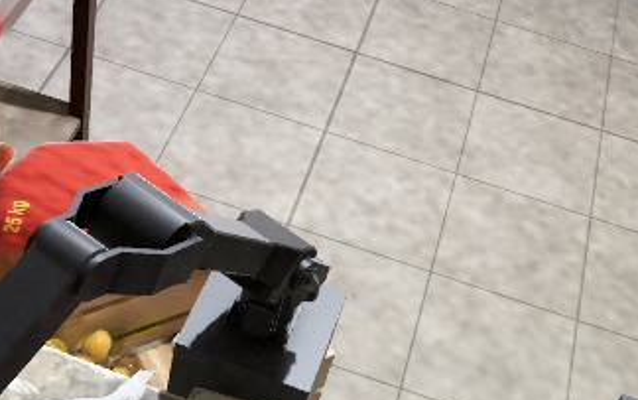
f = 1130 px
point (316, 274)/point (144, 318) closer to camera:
Point (316, 274)
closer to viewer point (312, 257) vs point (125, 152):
Point (312, 257)
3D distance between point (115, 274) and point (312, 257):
0.3 m
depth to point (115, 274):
0.7 m
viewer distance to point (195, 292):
1.8 m
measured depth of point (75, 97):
2.0 m
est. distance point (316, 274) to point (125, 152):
0.7 m
